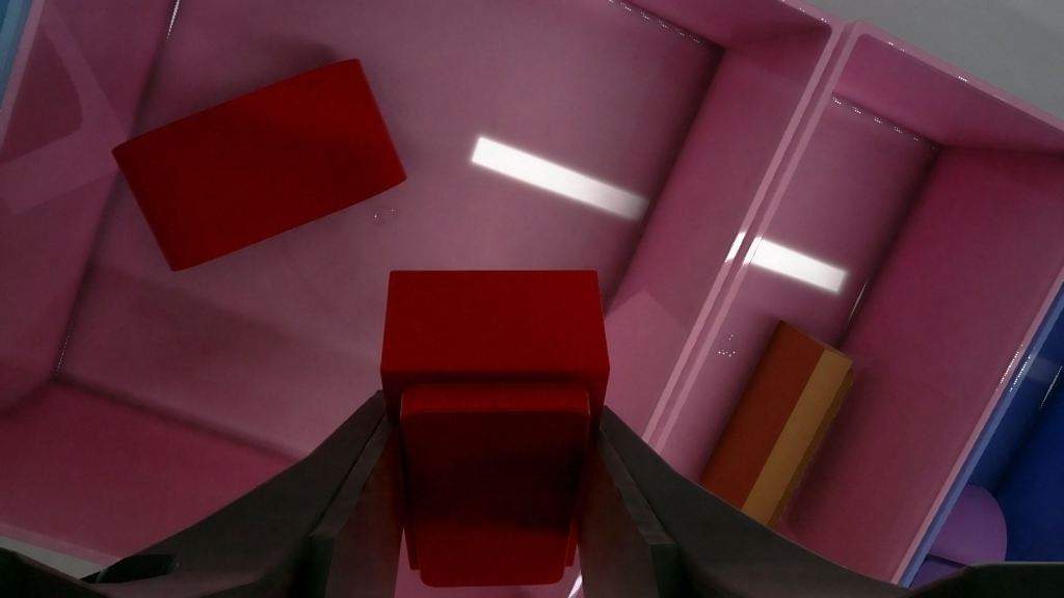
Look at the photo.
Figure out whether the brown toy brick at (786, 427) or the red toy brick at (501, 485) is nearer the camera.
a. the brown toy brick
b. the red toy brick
b
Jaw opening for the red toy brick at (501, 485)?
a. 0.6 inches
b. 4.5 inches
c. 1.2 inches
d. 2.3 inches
c
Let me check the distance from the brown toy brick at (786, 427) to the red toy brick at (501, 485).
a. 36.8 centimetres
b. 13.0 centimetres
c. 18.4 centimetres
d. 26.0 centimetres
b
